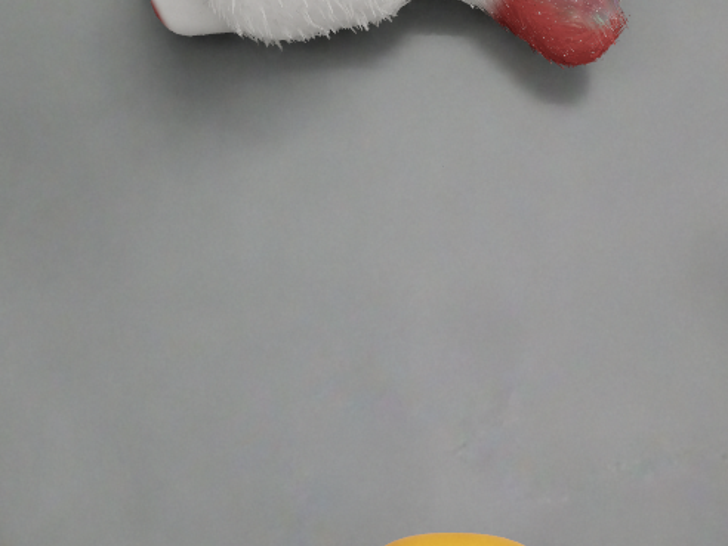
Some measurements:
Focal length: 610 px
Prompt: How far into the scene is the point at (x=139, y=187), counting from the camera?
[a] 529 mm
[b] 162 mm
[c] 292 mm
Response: c

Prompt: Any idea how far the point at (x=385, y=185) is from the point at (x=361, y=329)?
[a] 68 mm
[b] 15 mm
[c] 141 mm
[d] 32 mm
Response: a

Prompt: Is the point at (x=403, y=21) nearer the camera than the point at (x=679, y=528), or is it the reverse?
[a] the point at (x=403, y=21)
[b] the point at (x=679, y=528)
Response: b

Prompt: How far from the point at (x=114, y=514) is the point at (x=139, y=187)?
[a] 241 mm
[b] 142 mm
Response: b

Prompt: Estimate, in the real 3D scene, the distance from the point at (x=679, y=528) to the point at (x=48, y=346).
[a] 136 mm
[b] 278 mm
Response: b

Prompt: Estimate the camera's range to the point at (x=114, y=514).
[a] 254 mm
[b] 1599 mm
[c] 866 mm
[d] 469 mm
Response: a

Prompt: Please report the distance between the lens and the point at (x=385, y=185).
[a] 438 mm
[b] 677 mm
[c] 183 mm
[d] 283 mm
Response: d

